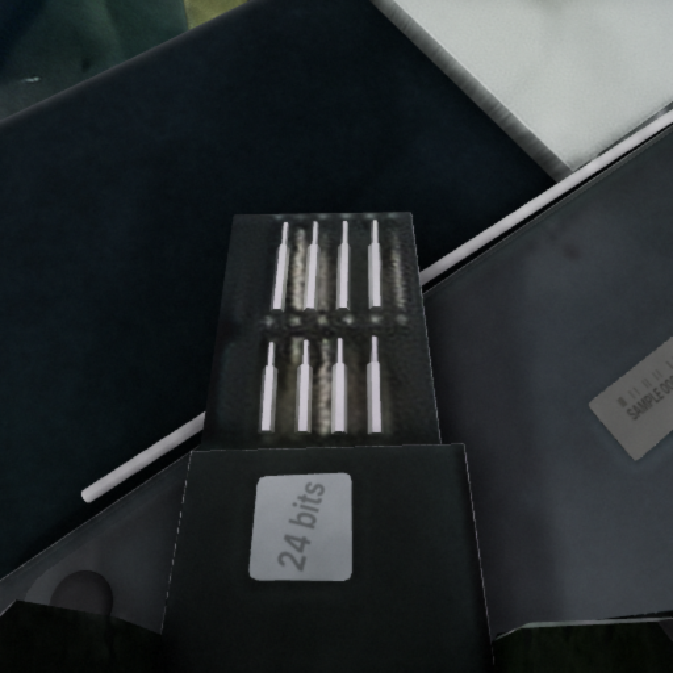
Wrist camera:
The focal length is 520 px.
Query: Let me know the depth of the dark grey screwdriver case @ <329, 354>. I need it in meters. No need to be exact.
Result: 0.12 meters.
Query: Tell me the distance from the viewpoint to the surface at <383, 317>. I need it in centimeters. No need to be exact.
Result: The camera is 12 centimeters from the surface at <383, 317>.
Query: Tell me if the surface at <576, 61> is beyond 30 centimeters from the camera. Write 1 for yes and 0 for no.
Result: 0
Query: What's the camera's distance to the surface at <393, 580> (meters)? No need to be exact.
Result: About 0.09 meters from the camera.
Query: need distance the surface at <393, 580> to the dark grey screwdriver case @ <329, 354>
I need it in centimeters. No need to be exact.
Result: Close to 5 centimeters.
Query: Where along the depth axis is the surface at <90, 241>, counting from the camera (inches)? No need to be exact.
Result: The depth is 7 inches.
